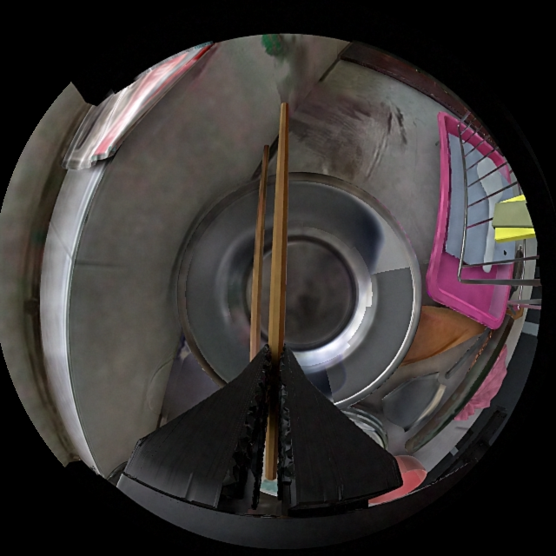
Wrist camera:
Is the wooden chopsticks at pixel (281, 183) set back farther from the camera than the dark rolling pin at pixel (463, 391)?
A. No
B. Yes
A
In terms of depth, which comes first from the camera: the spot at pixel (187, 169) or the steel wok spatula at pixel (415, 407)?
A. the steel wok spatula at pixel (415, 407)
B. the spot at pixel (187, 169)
B
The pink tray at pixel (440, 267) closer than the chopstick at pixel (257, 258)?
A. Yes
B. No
B
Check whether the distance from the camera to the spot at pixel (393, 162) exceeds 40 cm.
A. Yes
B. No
B
